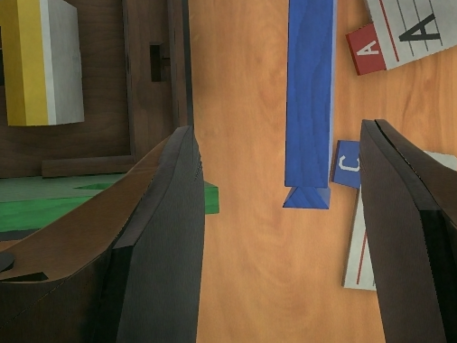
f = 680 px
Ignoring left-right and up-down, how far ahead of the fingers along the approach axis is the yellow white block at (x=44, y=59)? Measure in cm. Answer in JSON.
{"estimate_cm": 9.7}

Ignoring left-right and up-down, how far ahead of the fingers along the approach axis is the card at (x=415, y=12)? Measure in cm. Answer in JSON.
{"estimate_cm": 19.7}

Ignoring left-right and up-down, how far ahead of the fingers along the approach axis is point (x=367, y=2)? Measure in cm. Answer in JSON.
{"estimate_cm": 19.6}

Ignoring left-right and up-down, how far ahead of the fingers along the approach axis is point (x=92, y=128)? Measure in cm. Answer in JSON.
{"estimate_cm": 10.6}

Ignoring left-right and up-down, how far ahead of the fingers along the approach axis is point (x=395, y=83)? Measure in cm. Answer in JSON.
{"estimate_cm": 16.6}

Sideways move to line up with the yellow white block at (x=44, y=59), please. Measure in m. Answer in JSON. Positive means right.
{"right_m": -0.088}

